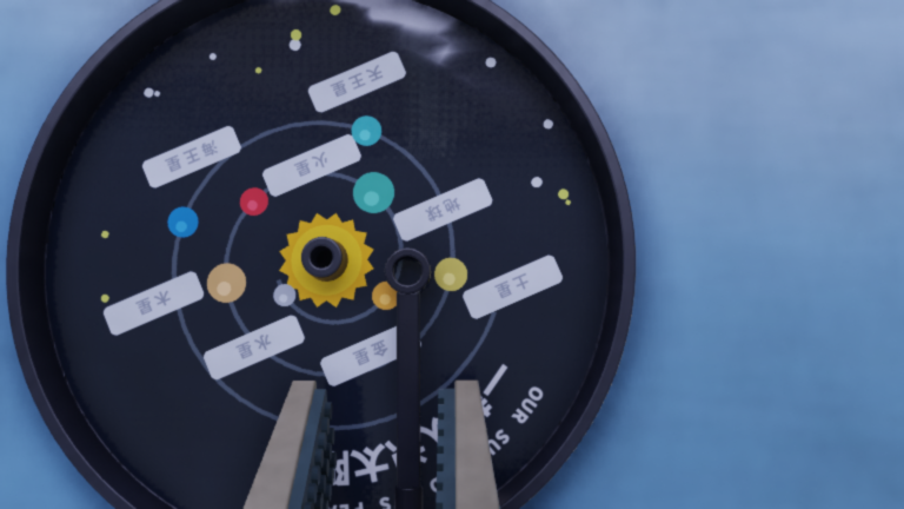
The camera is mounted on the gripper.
Which direction and how far sideways to align the fingertips with the black rod in cm?

right by 0.3 centimeters

Which direction and how far sideways to align the fingertips with pixel (x=185, y=284)?
A) right by 4.4 centimeters
B) left by 4.4 centimeters

B)

Which direction and how far sideways to align the fingertips with pixel (x=530, y=219)?
A) left by 2.9 centimeters
B) right by 2.9 centimeters

B)

Which direction and how far sideways to align the fingertips with pixel (x=240, y=337)?
A) right by 3.2 centimeters
B) left by 3.2 centimeters

B)

how far ahead of the gripper tips is the black rod along its axis
Give it in cm.

1.2 centimeters

